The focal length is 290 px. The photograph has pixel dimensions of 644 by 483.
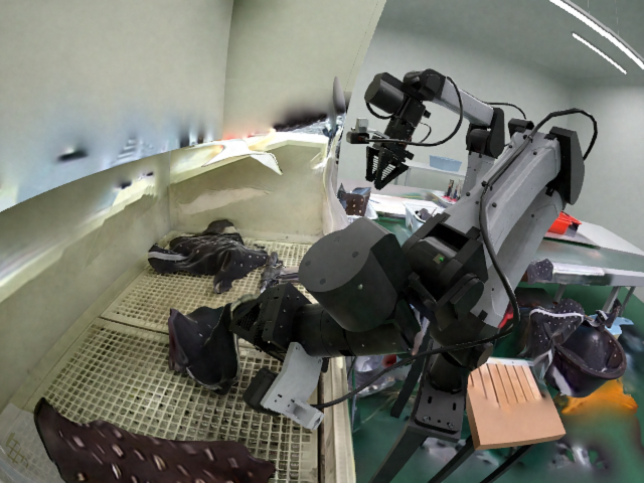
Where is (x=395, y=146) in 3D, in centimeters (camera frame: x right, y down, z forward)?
(14.5, -18.7, 53.4)

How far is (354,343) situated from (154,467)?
0.259 metres

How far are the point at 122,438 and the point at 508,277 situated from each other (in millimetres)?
502

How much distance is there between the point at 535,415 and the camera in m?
0.546

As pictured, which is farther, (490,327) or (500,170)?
(490,327)

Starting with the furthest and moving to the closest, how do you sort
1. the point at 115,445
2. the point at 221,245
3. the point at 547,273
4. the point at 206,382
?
the point at 547,273 → the point at 221,245 → the point at 206,382 → the point at 115,445

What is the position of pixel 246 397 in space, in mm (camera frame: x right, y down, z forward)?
(-71, 146, 236)

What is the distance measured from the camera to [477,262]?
0.229 metres

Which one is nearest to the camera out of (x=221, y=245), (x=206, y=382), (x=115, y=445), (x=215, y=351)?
(x=115, y=445)

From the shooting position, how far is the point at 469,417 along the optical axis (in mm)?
595

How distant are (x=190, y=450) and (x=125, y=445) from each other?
3.06 inches

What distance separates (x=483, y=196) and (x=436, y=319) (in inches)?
4.86

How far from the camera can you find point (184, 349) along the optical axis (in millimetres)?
392

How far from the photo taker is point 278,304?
10.60 inches

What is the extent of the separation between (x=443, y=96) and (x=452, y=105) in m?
0.040

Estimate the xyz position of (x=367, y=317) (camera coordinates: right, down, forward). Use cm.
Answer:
(3.3, 5.5, 20.2)

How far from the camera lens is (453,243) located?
0.266 metres

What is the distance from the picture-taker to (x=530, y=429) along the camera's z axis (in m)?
0.510

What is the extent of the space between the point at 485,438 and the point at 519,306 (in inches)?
31.78

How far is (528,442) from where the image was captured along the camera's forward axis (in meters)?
0.489

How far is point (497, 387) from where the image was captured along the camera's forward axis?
0.649 meters

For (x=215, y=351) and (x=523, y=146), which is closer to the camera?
(x=523, y=146)

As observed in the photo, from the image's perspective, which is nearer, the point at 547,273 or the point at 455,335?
the point at 455,335
